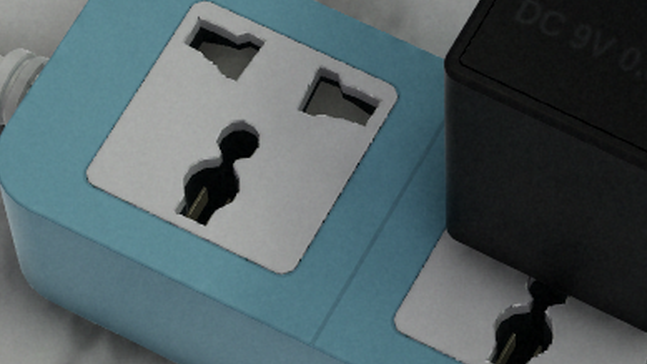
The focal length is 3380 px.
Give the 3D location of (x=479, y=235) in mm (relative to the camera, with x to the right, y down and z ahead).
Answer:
(22, 7, 466)

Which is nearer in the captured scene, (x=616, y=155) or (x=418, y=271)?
(x=616, y=155)

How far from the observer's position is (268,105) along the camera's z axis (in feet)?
1.588

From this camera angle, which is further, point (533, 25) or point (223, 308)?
point (223, 308)

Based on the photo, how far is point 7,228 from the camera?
512 millimetres

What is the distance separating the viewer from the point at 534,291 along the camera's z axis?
476 millimetres

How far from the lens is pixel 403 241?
0.473 m

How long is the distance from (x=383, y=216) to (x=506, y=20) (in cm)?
5.3

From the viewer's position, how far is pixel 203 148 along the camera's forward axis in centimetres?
48.1

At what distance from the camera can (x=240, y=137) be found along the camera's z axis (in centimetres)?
48.7

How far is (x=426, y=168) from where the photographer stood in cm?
47.9

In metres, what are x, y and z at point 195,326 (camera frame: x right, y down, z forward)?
(-0.018, 0.021, 0.483)

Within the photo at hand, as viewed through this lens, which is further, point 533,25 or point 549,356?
point 549,356

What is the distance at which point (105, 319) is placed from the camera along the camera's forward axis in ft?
1.639

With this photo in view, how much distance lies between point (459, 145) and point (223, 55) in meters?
0.061

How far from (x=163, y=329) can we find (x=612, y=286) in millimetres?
71
